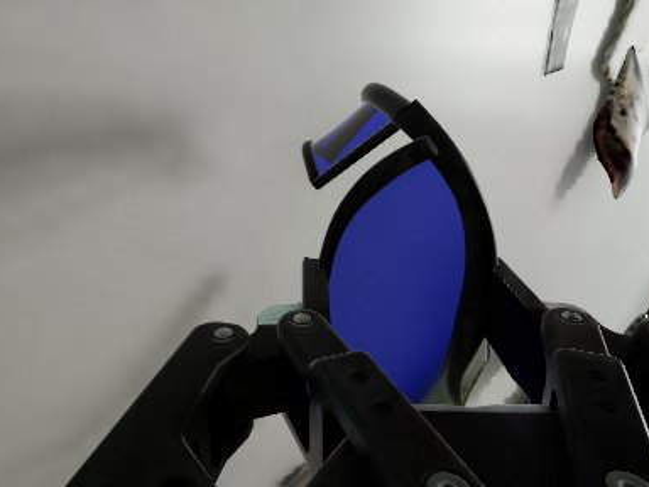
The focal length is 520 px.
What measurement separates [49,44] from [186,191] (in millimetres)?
65

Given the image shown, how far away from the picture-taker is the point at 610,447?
82mm

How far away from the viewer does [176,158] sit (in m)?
0.18

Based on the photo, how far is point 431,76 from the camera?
10.90 inches

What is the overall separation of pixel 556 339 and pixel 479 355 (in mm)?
368

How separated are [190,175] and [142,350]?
7.0 centimetres

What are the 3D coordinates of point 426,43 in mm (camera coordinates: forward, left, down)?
(264, -51, -100)

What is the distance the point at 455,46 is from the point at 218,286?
0.18m

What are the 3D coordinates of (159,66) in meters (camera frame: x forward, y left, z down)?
(0.164, 0.053, -0.057)

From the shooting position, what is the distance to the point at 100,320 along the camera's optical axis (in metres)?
0.18

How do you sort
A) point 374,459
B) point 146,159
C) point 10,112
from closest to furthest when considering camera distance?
point 374,459 → point 10,112 → point 146,159

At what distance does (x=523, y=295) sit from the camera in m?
0.14

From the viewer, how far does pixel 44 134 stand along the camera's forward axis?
145mm

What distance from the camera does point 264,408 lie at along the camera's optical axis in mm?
121

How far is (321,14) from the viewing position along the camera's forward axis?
0.21 metres

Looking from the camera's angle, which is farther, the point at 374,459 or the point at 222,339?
the point at 222,339
